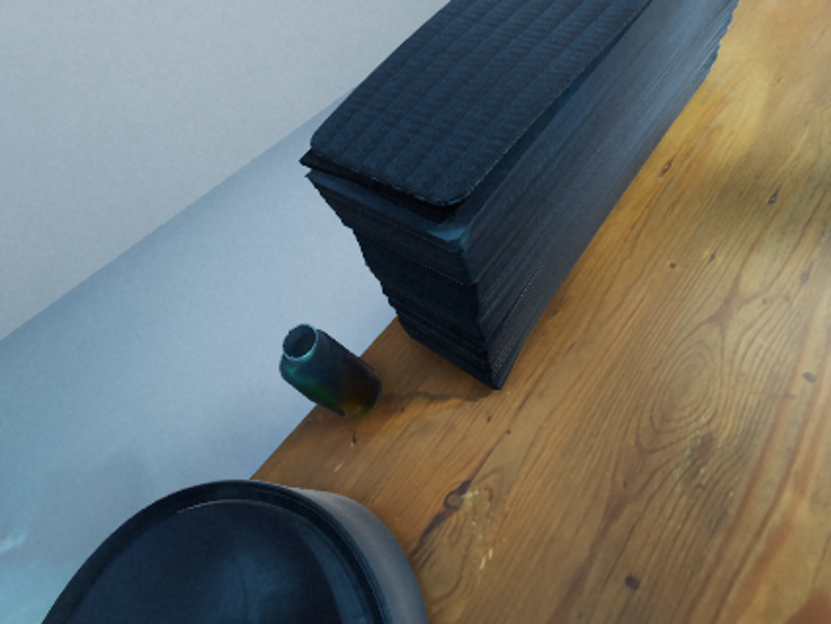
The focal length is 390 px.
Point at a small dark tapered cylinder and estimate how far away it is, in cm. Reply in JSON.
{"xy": [328, 377], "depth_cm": 25.6}
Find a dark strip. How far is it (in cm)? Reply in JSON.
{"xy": [449, 82], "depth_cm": 18.5}
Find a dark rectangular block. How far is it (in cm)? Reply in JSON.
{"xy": [342, 172], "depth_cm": 17.8}
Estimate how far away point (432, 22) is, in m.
0.214
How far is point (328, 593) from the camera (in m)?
0.179
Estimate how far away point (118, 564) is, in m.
0.204
